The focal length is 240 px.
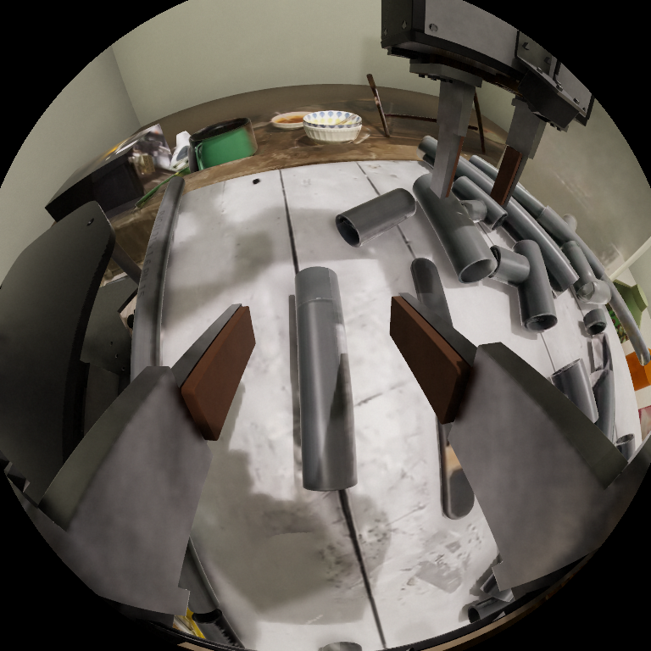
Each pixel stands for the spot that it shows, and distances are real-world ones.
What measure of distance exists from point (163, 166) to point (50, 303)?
0.583 metres

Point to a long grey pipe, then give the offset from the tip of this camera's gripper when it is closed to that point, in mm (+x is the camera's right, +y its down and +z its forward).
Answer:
(144,352), offset (-112, 19, 38)

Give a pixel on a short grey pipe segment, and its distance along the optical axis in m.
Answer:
[402,206], 0.167 m

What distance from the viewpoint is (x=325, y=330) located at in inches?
4.72

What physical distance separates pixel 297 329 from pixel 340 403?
46 mm

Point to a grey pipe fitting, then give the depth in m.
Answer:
[536,288], 0.132 m

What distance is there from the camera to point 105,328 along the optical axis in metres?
0.318

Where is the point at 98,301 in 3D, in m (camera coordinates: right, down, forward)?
(-0.464, -0.049, 0.343)

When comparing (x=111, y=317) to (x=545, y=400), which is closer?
(x=545, y=400)

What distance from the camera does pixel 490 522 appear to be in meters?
0.026

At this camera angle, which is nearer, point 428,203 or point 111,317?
point 428,203

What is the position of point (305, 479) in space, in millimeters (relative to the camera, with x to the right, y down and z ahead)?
(-9, 70, 95)

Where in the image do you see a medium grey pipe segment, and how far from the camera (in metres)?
(329, 442), 0.098 metres

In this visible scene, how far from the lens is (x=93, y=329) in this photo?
0.317 meters

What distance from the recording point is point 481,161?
21.2 centimetres

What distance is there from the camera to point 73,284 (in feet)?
0.424

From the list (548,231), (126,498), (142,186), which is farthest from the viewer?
(142,186)

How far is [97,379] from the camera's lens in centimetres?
23.2

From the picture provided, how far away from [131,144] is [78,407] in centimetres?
59.1

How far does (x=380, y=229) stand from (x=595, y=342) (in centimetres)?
24.0

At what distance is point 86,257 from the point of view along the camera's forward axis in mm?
142
